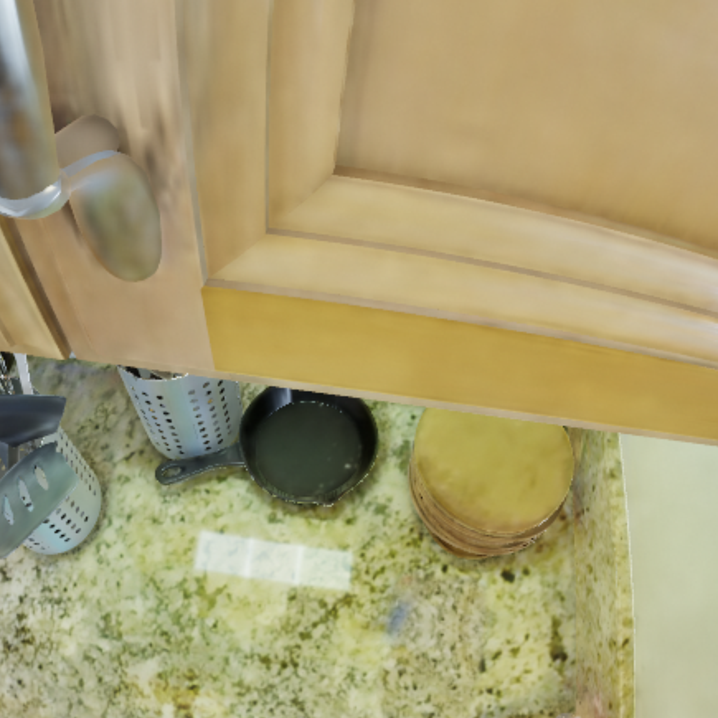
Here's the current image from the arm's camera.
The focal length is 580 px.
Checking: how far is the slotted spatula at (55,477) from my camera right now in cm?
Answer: 37.5
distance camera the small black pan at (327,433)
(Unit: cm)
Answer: 67.9
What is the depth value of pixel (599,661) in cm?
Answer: 49.4
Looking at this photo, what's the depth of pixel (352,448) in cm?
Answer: 67.1
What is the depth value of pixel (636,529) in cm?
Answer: 52.8
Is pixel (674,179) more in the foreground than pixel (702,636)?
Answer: Yes
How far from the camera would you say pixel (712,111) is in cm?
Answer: 6.8
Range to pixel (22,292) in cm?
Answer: 10.7
